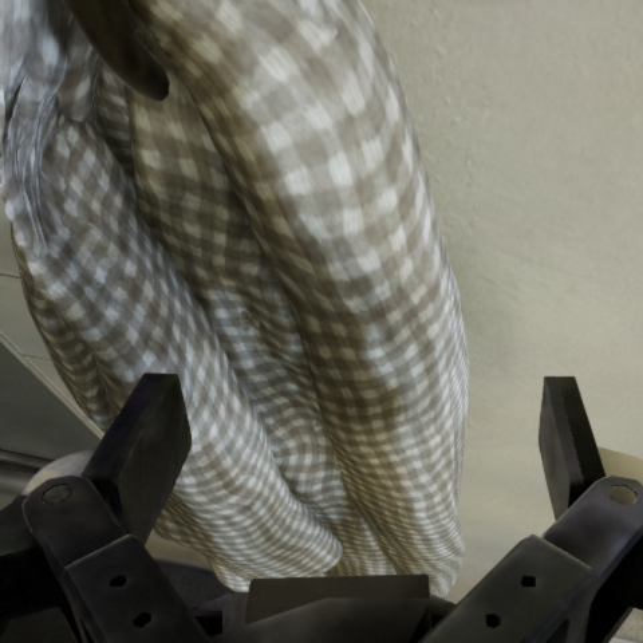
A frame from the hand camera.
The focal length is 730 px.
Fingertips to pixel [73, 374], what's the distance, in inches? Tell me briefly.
roughly 4.9in
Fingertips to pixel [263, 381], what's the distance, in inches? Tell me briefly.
roughly 3.2in
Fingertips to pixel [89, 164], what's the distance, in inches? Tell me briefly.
roughly 3.6in
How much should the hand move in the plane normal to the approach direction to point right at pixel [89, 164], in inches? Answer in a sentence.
Shift 2.8in to the left and 1.8in up.
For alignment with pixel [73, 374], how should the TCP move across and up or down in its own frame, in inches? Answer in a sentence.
Move 4.2in to the left and 1.4in down.
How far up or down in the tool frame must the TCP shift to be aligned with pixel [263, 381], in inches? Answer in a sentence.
Shift 1.6in down.
